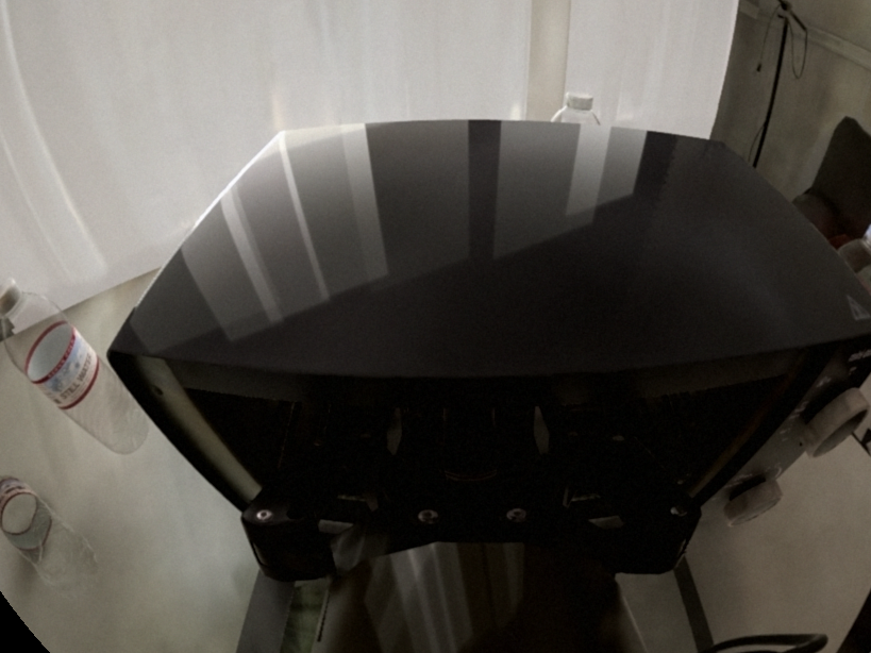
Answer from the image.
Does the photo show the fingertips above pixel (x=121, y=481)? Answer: Yes.
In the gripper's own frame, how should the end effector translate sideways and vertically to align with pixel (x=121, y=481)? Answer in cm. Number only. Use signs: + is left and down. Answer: [+31.8, +12.3]
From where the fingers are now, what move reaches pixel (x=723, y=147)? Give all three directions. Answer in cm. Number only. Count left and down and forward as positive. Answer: [-19.8, -16.3, +6.2]
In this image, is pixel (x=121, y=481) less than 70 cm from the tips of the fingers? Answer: Yes.
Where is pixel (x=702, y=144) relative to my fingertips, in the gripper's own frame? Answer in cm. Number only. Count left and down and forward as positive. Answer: [-17.6, -16.3, +6.1]
